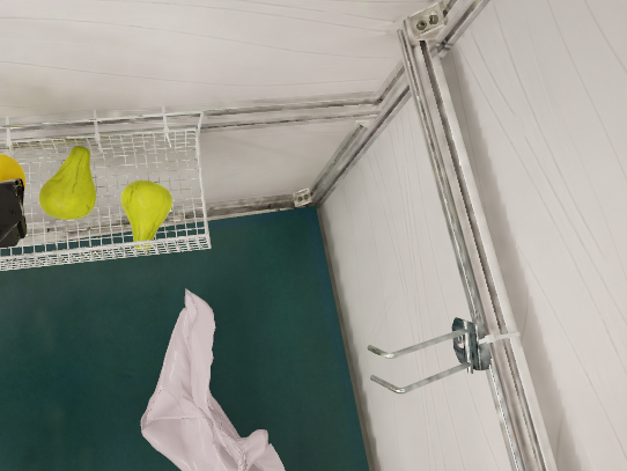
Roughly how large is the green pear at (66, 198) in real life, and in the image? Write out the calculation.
True size: about 7.6 cm
Endpoints: (52, 217), (90, 169)
Size in the image = sqrt((90 - 52)^2 + (217 - 169)^2) = 61 px
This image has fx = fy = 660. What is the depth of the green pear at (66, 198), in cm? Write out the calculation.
Distance = focal length * true size / size in the image = 660 * 7.6 / 61 = 82.2 cm
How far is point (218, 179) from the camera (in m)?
1.168
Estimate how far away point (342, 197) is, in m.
1.204
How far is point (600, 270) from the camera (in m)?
0.567
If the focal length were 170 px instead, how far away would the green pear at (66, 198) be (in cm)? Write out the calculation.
Distance = focal length * true size / size in the image = 170 * 7.6 / 61 = 21.2 cm
